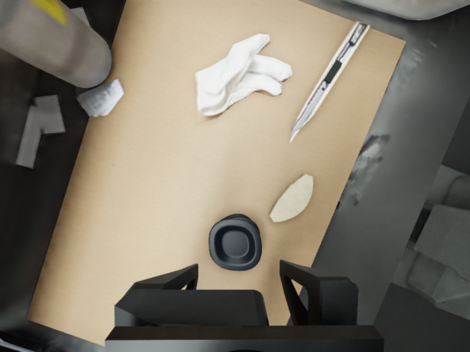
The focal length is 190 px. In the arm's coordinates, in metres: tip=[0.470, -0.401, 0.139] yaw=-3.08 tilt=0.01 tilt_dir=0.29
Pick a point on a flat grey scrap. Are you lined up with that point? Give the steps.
Flat grey scrap: pixel (42, 121)
Going straight down, the gripper lands at: (238, 243)
Gap right in the image ≈ -0.245 m
Gap up in the image ≈ 0.149 m
Image right, in the arm's axes = (cos(yaw), sin(yaw)) = (cos(-3.08), sin(-3.08)) = (-0.998, -0.062)
Image up, in the arm's axes = (-sin(yaw), cos(yaw)) = (0.062, -0.998)
Move = gap right * image right + gap up * image up = -0.245 * (-0.998, -0.062) + 0.149 * (0.062, -0.998) = (0.254, -0.134) m
Target = tip + move = (0.470, -0.401) + (0.254, -0.134) = (0.724, -0.535) m
Distance to move = sqrt(0.254^2 + (-0.134)^2) = 0.287 m
Lined up (within 0.02 m)? 0.287 >= 0.02, so no
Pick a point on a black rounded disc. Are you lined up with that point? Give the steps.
Black rounded disc: pixel (242, 236)
Going straight down, the gripper lands at: (238, 243)
Gap right in the image ≈ 0.006 m
Gap up in the image ≈ 0.009 m
Image right, in the arm's axes = (cos(yaw), sin(yaw)) = (cos(-3.08), sin(-3.08)) = (-0.998, -0.062)
Image up, in the arm's axes = (-sin(yaw), cos(yaw)) = (0.062, -0.998)
Move = gap right * image right + gap up * image up = 0.006 * (-0.998, -0.062) + 0.009 * (0.062, -0.998) = (-0.005, -0.009) m
Target = tip + move = (0.470, -0.401) + (-0.005, -0.009) = (0.465, -0.410) m
Distance to move = sqrt((-0.005)^2 + (-0.009)^2) = 0.010 m
Lined up (within 0.02 m)? 0.010 < 0.02, so yes
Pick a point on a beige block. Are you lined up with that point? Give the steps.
Beige block: pixel (295, 192)
Going straight down, the gripper lands at: (238, 243)
Gap right in the image ≈ 0.068 m
Gap up in the image ≈ 0.061 m
Image right, in the arm's axes = (cos(yaw), sin(yaw)) = (cos(-3.08), sin(-3.08)) = (-0.998, -0.062)
Image up, in the arm's axes = (-sin(yaw), cos(yaw)) = (0.062, -0.998)
Move = gap right * image right + gap up * image up = 0.068 * (-0.998, -0.062) + 0.061 * (0.062, -0.998) = (-0.064, -0.065) m
Target = tip + move = (0.470, -0.401) + (-0.064, -0.065) = (0.406, -0.466) m
Distance to move = sqrt((-0.064)^2 + (-0.065)^2) = 0.091 m
Lined up (within 0.02 m)? 0.091 >= 0.02, so no
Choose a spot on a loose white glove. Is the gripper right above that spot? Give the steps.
Loose white glove: pixel (251, 71)
Going straight down, the gripper lands at: (238, 243)
Gap right in the image ≈ 0.017 m
Gap up in the image ≈ 0.204 m
Image right, in the arm's axes = (cos(yaw), sin(yaw)) = (cos(-3.08), sin(-3.08)) = (-0.998, -0.062)
Image up, in the arm's axes = (-sin(yaw), cos(yaw)) = (0.062, -0.998)
Move = gap right * image right + gap up * image up = 0.017 * (-0.998, -0.062) + 0.204 * (0.062, -0.998) = (-0.004, -0.205) m
Target = tip + move = (0.470, -0.401) + (-0.004, -0.205) = (0.466, -0.606) m
Distance to move = sqrt((-0.004)^2 + (-0.205)^2) = 0.205 m
Lined up (within 0.02 m)? 0.205 >= 0.02, so no
